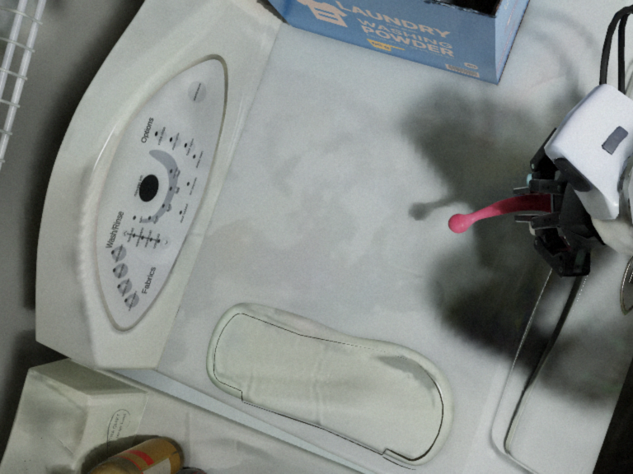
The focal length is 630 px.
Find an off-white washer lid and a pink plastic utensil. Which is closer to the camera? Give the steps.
Off-white washer lid: at (397, 425), depth ≈ 76.8 cm
Pink plastic utensil: at (532, 203), depth ≈ 64.1 cm
Comparison: 64.1 < 76.8
Closer: pink plastic utensil
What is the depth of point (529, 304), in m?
0.760
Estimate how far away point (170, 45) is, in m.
0.729
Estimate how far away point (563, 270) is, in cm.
55.6
